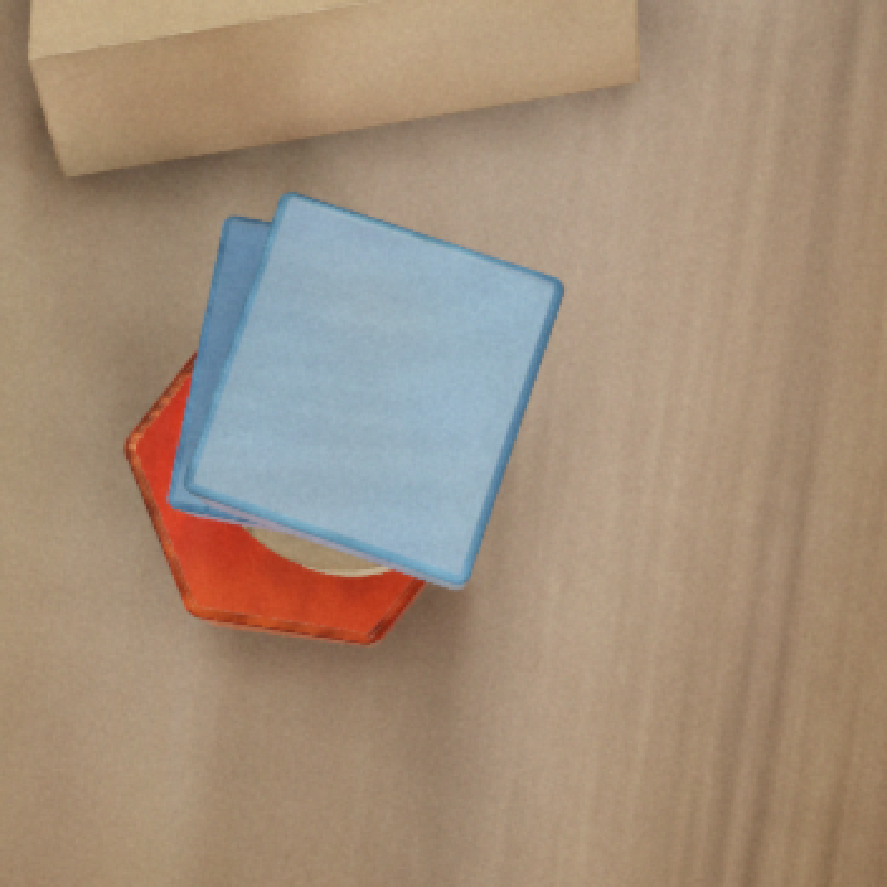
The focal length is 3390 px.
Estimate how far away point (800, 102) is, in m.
0.437
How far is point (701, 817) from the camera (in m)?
0.435
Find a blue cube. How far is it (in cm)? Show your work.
Pixel: (308, 401)
Edge pixels: (321, 544), (424, 234)
Span in pixels = sqrt((424 - 321)^2 + (544 - 234)^2) = 327 px
Real span ≈ 3.0 cm
Depth = focal length * real span / span in pixels = 3390 * 3.0 / 327 = 31.1 cm
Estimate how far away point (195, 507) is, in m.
0.341
